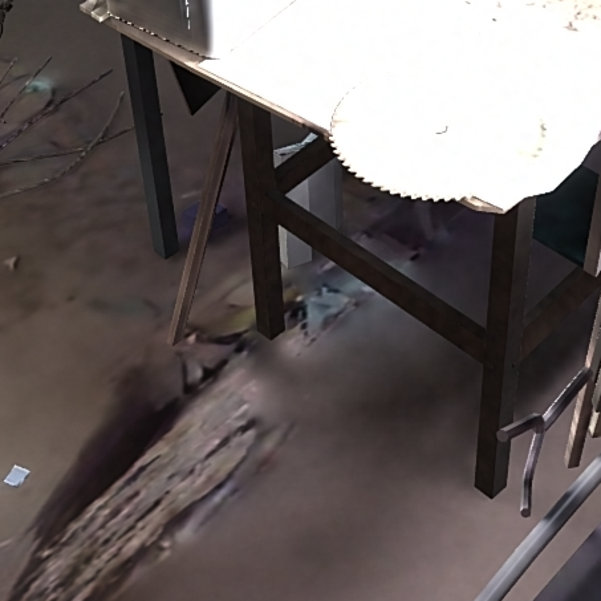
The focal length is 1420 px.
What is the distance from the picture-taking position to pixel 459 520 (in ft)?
8.688

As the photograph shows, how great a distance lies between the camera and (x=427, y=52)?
2.107 metres

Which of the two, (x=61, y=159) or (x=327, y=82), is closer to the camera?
(x=327, y=82)

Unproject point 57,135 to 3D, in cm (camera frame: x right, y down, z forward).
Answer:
(-61.6, -41.7, 356.2)

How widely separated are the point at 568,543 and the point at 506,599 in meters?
0.165

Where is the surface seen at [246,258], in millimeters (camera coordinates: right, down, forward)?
(-122, -95, 3189)

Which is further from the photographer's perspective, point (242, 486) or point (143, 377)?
point (143, 377)

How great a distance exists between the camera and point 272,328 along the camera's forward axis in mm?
2980

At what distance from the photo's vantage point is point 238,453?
279.7 centimetres

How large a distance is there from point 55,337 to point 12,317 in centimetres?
12.4

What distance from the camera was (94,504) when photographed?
8.970 feet

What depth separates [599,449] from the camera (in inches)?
107.89

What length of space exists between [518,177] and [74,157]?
1815 millimetres

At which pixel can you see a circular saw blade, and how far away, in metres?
[476,147], 1.946 metres

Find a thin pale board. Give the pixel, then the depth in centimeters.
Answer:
(323, 24), 216.8 centimeters

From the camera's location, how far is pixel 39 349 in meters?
3.037

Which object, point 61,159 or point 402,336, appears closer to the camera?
point 402,336

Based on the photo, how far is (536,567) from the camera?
2.567m

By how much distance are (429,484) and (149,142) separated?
0.911m
